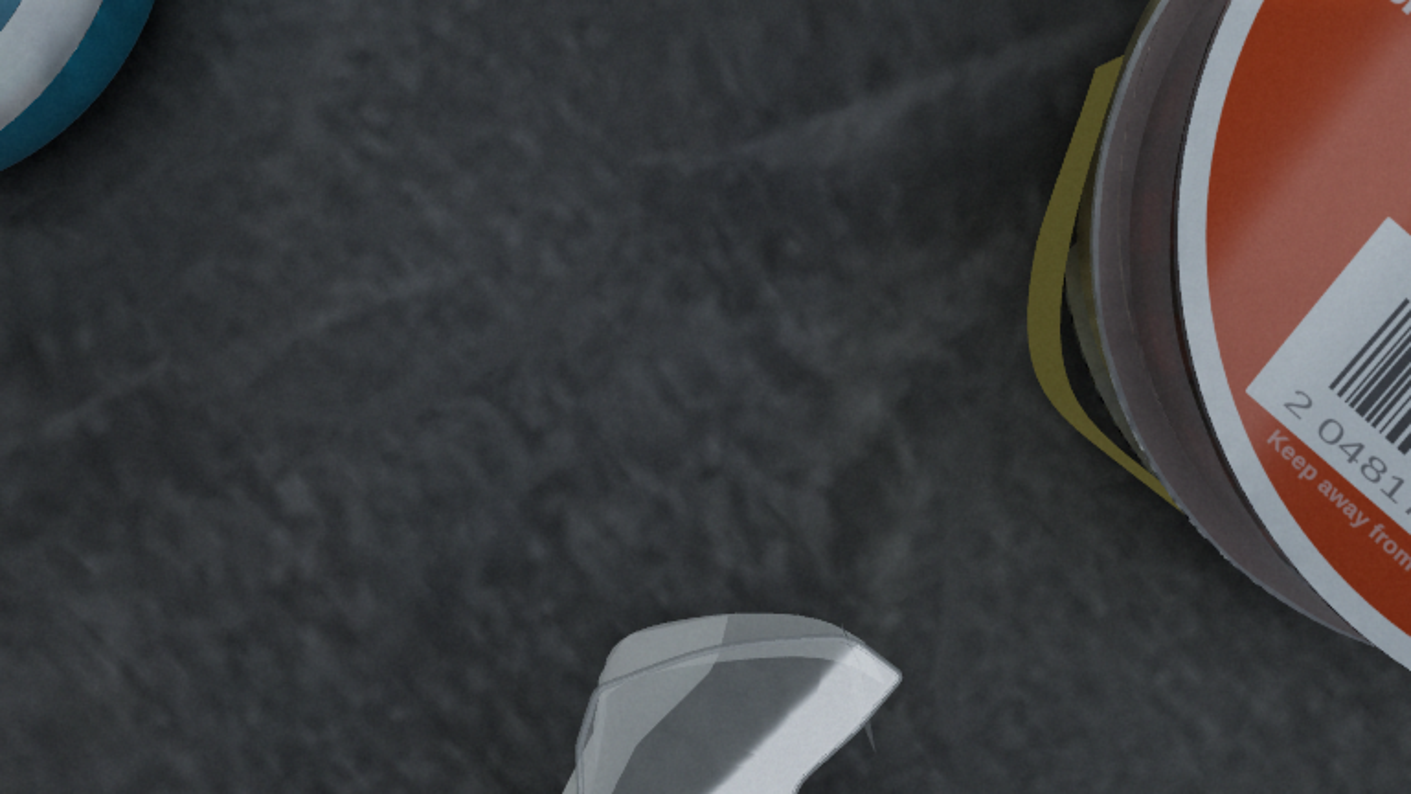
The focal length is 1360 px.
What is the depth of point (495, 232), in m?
0.171
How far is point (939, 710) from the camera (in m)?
0.176
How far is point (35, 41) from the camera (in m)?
0.147
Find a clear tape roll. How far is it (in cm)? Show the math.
Location: (706, 721)
Edges: (587, 703), (883, 703)
Span in the image = 883 − 587 = 296 px
Physical span ≈ 3.3 cm
Depth = focal length × physical span / span in the image = 1360 × 3.3 / 296 = 15.2 cm
